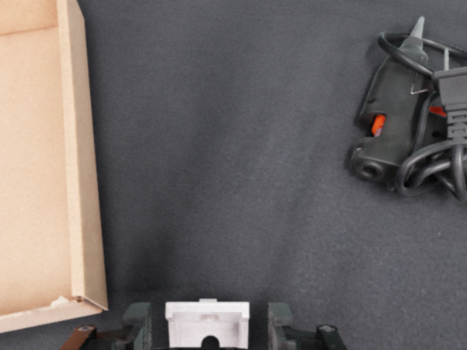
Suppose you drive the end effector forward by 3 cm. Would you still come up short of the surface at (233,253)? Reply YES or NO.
YES
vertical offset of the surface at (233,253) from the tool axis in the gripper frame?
up: 2.0 cm
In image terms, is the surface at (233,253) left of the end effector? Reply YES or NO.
NO
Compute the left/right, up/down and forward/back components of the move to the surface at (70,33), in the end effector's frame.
left: 8.1 cm, up: 14.1 cm and forward: 7.1 cm
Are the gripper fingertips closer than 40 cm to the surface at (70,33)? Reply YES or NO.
YES
